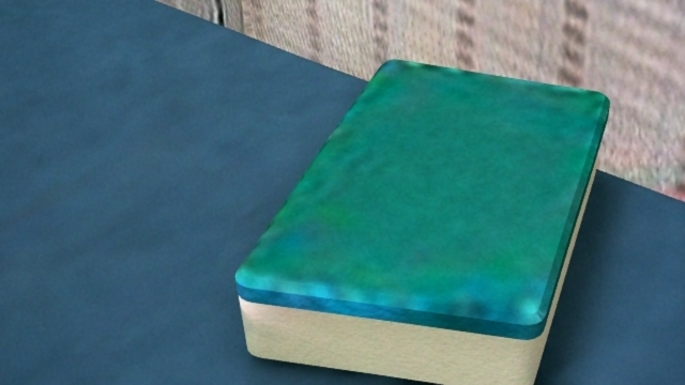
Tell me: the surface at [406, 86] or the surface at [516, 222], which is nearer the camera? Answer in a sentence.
From the camera's viewpoint, the closer of the surface at [406, 86] and the surface at [516, 222] is the surface at [516, 222].
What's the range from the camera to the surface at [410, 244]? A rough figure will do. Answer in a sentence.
The distance from the camera to the surface at [410, 244] is 0.23m.
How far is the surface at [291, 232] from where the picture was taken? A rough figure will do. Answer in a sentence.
In this image, the depth of the surface at [291, 232] is roughly 0.23m.
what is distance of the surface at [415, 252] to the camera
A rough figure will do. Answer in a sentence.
By my estimate, the surface at [415, 252] is 0.22m from the camera.
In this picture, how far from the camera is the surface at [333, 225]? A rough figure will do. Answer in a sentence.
The depth of the surface at [333, 225] is 0.23m.
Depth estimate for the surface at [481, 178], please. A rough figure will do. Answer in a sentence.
The surface at [481, 178] sits 0.24m from the camera.
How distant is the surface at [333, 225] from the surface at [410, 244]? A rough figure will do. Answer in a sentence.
Taking depth into account, the surface at [410, 244] and the surface at [333, 225] are 0.02m apart.
